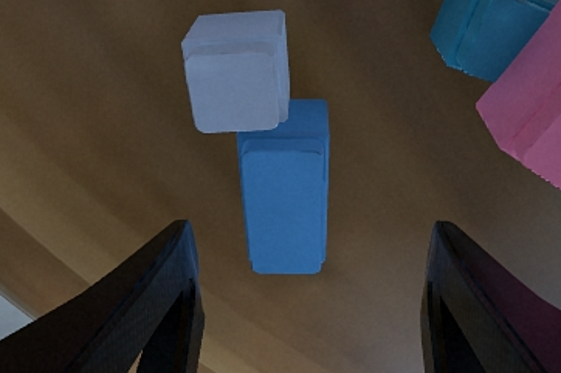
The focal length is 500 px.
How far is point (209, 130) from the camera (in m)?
0.100
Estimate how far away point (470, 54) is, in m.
0.092
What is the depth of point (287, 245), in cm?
11.7
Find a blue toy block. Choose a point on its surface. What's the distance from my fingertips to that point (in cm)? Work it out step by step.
Where the fingertips would meet: at (309, 249), depth ≈ 10.0 cm
Blue toy block: at (289, 178), depth ≈ 10.7 cm
Forward = object depth - fingertip depth = 10.7 - 10.0 = 0.7 cm
Right of the fingertips ≈ -0.4 cm
Down from the fingertips ≈ -1.4 cm
Straight-line distance = √(forward² + right² + down²) = √(0.7² + (-0.4)² + (-1.4)²) = 1.6 cm
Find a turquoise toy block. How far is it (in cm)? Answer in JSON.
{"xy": [488, 36], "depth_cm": 9.1}
